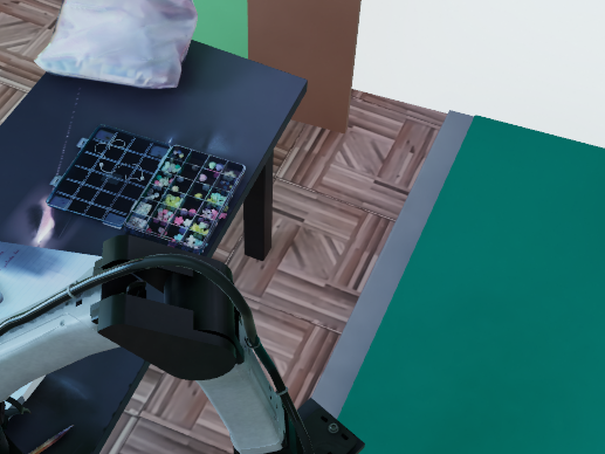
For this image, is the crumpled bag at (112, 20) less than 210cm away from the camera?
yes
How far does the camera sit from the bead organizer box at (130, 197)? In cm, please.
139
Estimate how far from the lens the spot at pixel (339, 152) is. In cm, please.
207
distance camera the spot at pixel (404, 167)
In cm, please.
205
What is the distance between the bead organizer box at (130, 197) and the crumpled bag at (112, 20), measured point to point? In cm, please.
31
